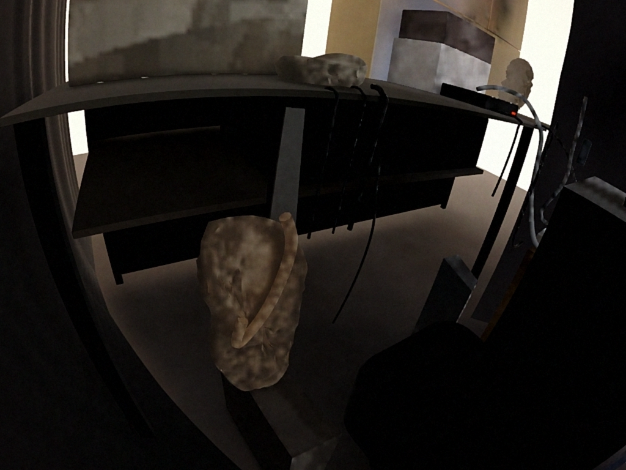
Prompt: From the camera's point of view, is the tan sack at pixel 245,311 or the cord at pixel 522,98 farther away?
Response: The cord

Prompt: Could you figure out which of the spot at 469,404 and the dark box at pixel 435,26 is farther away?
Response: The dark box at pixel 435,26

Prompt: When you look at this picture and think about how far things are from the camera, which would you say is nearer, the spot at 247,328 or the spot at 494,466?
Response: The spot at 494,466

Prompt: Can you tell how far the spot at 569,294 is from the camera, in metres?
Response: 0.151 m

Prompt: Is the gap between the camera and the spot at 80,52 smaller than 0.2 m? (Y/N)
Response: N

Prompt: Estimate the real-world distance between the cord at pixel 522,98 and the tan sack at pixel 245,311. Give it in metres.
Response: 0.848 m

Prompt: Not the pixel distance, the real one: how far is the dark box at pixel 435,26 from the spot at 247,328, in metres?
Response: 0.899 m

